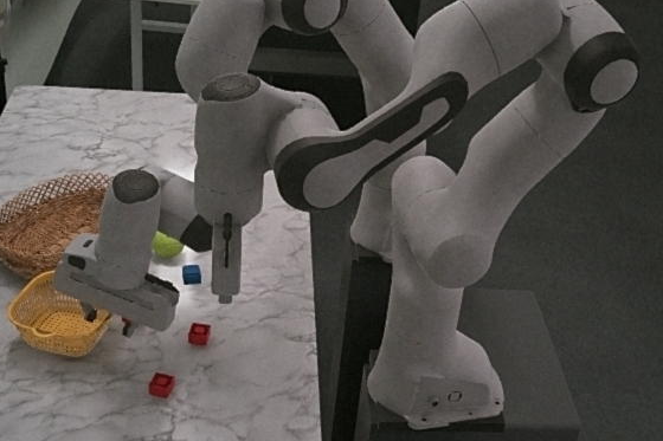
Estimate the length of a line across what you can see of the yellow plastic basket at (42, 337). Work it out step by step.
Actual size ≈ 15.8 cm
Opposite edges: (20, 292), (94, 345)
Size in pixels = √((94 - 20)² + (345 - 292)²) = 91 px
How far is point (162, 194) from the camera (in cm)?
156.5
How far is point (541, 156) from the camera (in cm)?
138.5
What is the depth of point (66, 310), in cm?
172.9
